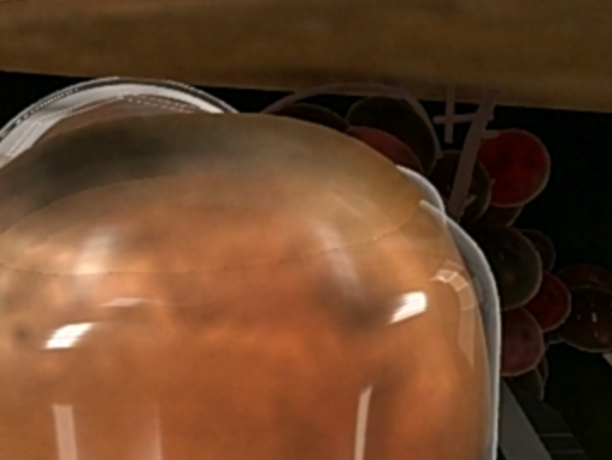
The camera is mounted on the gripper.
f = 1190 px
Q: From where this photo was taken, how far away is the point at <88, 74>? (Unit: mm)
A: 275
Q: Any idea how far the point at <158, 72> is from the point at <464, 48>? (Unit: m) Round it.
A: 0.09
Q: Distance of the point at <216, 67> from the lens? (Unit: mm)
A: 245
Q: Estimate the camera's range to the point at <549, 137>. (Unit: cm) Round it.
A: 36
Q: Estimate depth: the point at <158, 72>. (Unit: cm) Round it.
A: 26
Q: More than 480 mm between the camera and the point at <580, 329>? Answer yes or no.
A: no
